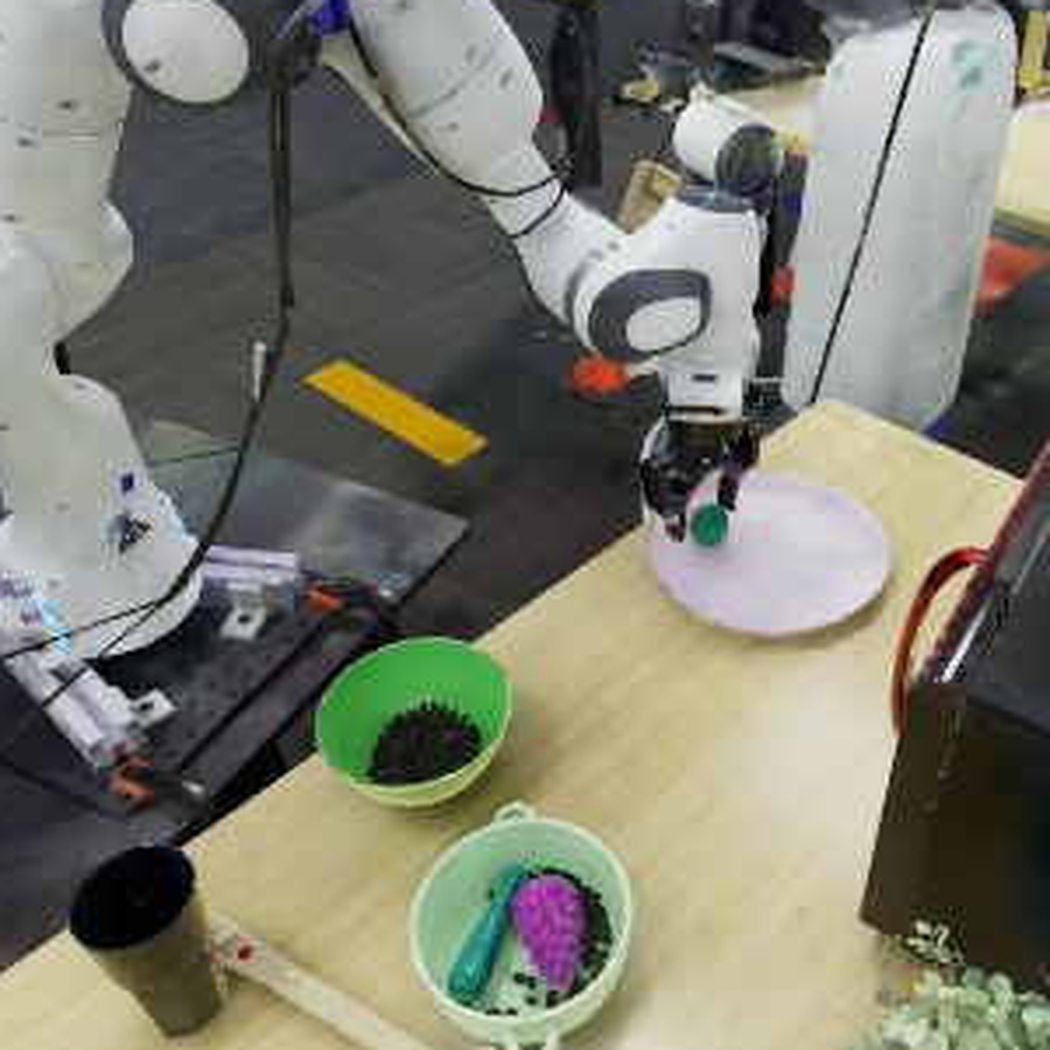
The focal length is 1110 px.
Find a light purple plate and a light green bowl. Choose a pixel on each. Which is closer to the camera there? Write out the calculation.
Light purple plate: pixel (771, 551), depth ≈ 115.6 cm
Light green bowl: pixel (467, 866), depth ≈ 83.4 cm
Depths: 83.4 < 115.6
Closer: light green bowl
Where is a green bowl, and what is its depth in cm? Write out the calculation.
Position in the image: (442, 666)
Edge pixels: (352, 783), (484, 651)
Span in the image = sqrt((484 - 352)^2 + (783 - 651)^2) = 187 px
True span ≈ 15.0 cm
Depth = focal length * true span / span in the image = 1110 * 15.0 / 187 = 89.0 cm
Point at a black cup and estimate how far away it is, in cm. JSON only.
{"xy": [134, 918], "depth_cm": 75.7}
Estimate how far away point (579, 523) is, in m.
2.489
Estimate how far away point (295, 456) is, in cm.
271.4
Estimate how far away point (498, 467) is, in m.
2.663
